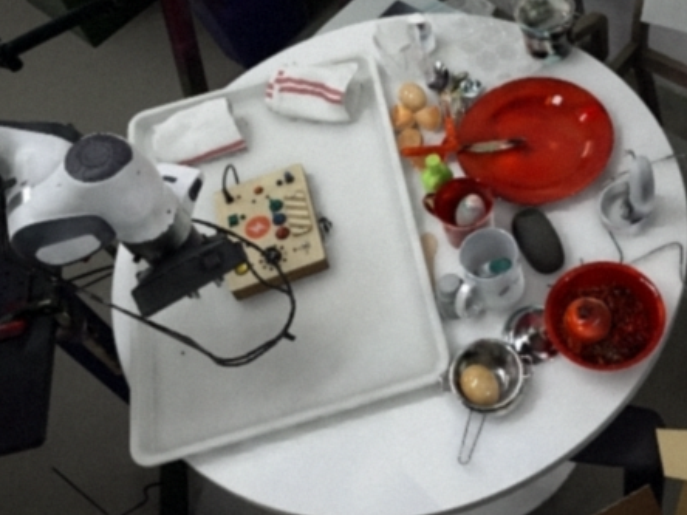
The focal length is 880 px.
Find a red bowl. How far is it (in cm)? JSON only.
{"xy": [553, 317], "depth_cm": 121.6}
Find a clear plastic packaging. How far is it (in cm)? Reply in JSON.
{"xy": [492, 64], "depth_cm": 155.4}
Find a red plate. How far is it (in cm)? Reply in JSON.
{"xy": [525, 175], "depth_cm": 140.8}
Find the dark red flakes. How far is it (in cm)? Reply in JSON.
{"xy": [627, 331], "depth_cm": 119.7}
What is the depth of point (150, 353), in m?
1.307
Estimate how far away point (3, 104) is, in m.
2.745
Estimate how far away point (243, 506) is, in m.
1.888
